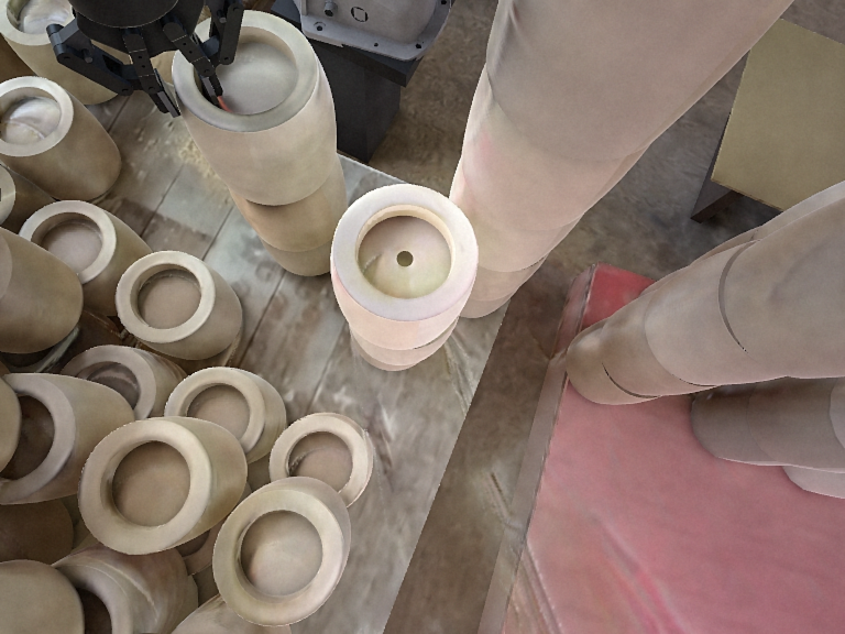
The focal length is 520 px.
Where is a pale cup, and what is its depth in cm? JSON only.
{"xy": [379, 287], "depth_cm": 45.4}
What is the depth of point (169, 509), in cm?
52.2
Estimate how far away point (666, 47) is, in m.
0.23
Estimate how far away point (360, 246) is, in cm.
46.1
